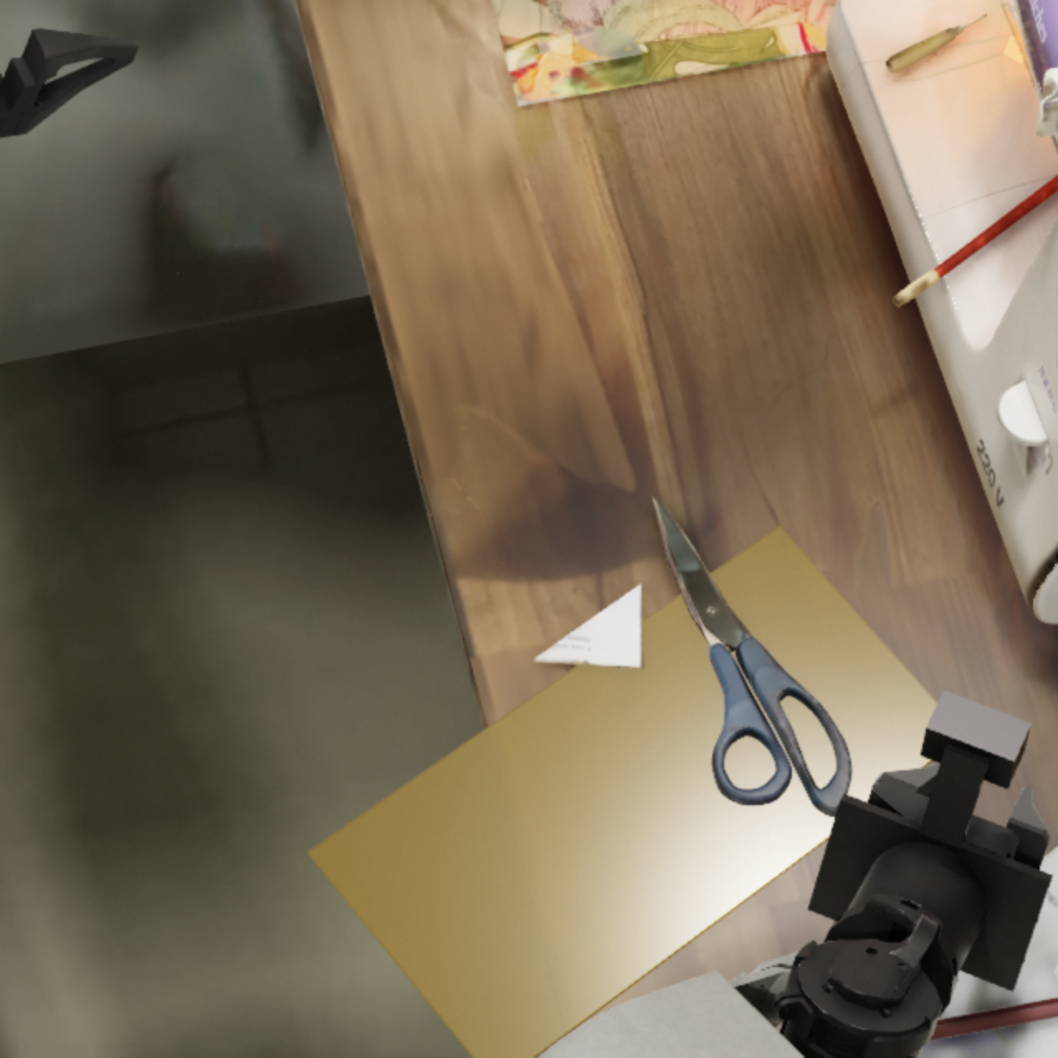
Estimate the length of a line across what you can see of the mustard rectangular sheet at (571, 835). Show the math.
Actual size ≈ 15.1 cm
Endpoints: (493, 722), (661, 964)
Size in pixels = √((661 − 493)² + (964 − 722)²) = 295 px
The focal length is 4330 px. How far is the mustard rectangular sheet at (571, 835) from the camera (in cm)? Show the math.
Depth = focal length × actual size / size in pixels = 4330 × 15.1 / 295 = 221.6 cm
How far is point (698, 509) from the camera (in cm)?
220.6
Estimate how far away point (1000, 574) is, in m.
2.188
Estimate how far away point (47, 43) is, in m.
2.297
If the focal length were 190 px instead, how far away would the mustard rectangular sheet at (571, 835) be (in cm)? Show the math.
Depth = focal length × actual size / size in pixels = 190 × 15.1 / 295 = 9.7 cm
